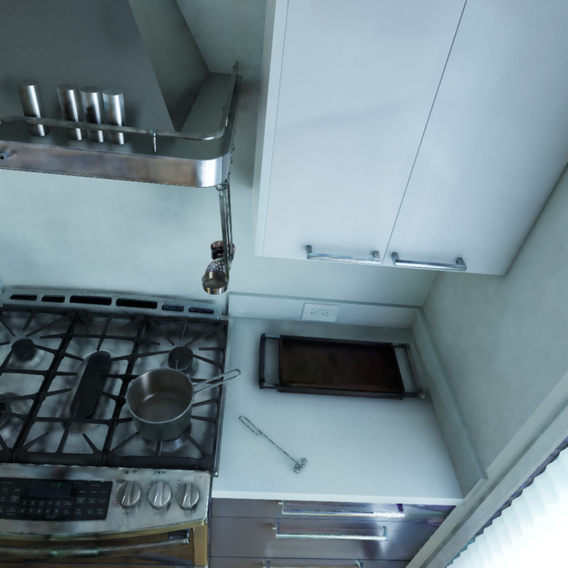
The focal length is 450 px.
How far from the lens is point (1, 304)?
151.7 cm

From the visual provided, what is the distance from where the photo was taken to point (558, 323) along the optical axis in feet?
3.046

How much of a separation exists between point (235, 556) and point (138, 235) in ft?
3.583

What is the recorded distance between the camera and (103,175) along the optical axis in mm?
761

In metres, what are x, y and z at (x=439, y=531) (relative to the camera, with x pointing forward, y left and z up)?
(1.399, -0.480, -0.763)

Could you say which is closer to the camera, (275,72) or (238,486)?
(275,72)

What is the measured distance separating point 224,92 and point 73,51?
0.330 metres

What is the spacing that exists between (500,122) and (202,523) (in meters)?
1.109

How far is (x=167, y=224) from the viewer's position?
1.389 m

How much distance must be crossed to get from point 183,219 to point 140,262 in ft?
0.754

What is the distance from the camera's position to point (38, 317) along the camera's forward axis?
1498 mm

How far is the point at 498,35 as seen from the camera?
0.777 metres

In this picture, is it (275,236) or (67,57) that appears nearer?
(67,57)

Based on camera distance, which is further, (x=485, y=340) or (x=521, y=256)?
(x=485, y=340)

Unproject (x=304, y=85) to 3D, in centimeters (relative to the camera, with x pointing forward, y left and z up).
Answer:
(82.5, -3.8, 36.0)

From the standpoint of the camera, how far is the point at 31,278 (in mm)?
1517

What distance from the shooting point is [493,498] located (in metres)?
1.147
